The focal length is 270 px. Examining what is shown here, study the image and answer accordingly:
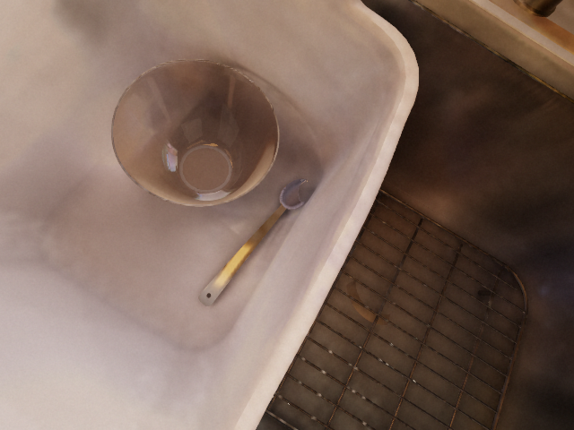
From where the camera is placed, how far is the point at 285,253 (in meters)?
0.29

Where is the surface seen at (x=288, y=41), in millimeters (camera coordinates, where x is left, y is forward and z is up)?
(-2, 269, 171)

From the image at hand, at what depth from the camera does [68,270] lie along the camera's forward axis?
30.2 centimetres

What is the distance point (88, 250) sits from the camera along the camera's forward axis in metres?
0.32

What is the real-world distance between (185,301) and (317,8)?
32.6 centimetres

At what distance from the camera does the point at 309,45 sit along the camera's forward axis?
10.24 inches

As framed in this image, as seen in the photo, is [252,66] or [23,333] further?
[252,66]

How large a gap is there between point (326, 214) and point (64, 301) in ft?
0.82

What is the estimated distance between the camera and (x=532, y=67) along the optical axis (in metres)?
0.22

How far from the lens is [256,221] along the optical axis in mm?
358

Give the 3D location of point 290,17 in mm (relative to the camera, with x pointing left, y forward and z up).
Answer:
(-3, 250, 181)

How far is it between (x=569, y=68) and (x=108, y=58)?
41.4 centimetres

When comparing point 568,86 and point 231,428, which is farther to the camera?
point 568,86

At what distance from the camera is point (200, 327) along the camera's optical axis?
0.32 metres

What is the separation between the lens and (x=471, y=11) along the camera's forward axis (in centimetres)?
21.5

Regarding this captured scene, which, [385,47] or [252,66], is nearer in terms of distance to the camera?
[385,47]

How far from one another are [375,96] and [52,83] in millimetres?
291
